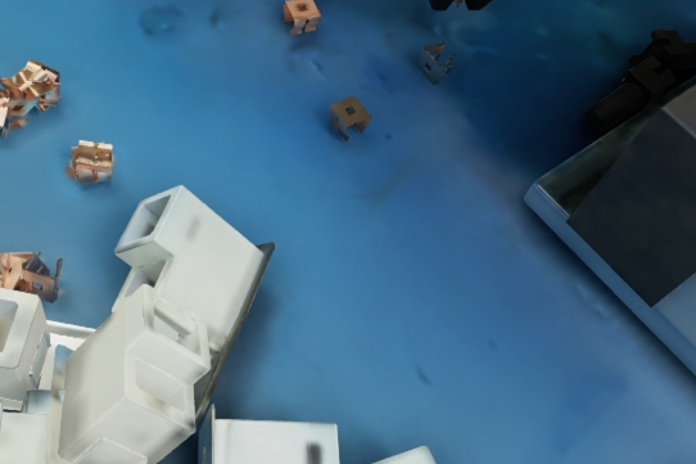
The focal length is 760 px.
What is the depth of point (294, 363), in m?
0.158
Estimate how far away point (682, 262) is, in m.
0.148
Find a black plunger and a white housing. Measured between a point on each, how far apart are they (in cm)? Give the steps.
Black plunger: at (647, 89), depth ≈ 18.8 cm
White housing: at (159, 252), depth ≈ 13.9 cm
Offset in the image plane ≈ 12.0 cm
Depth offset = 18.8 - 13.9 = 4.9 cm
Straight-line distance = sqrt(offset in the image plane^2 + depth offset^2) = sqrt(12.0^2 + 4.9^2) = 13.0 cm
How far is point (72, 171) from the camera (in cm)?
17.5
